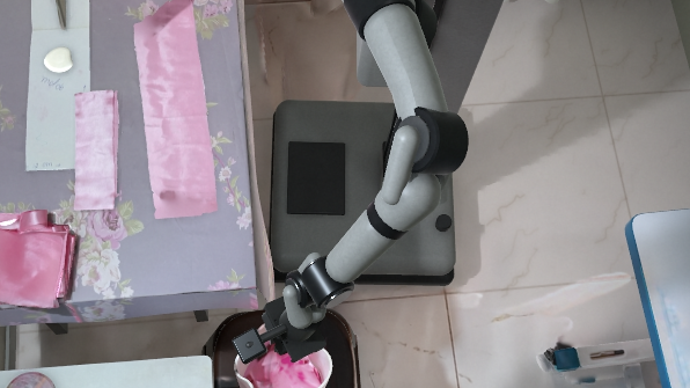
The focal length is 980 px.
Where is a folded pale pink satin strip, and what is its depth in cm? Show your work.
Pixel: (89, 134)
Edge pixels: (75, 150), (116, 150)
Apparent size = 116 - 75 = 41 px
Actual size: about 7.1 cm
Distance = focal length * actual size / apparent size = 980 * 7.1 / 41 = 169.7 cm
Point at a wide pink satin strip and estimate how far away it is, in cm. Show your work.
Pixel: (164, 86)
Edge pixels: (142, 104), (204, 97)
Apparent size = sqrt((204 - 142)^2 + (104 - 97)^2) = 62 px
Actual size: about 11.1 cm
Distance = focal length * actual size / apparent size = 980 * 11.1 / 62 = 175.5 cm
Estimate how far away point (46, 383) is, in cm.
167.9
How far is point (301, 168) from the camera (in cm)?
253.1
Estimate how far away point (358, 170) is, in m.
2.548
